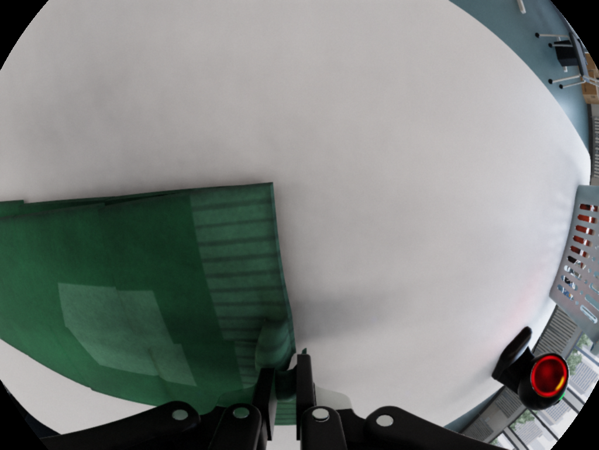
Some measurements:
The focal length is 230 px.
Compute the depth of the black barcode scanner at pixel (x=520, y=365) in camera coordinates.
8.1 in
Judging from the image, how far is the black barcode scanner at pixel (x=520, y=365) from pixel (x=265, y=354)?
17.2 in
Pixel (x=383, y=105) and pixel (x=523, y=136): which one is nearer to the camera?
pixel (x=383, y=105)
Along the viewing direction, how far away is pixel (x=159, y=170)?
3.4 in
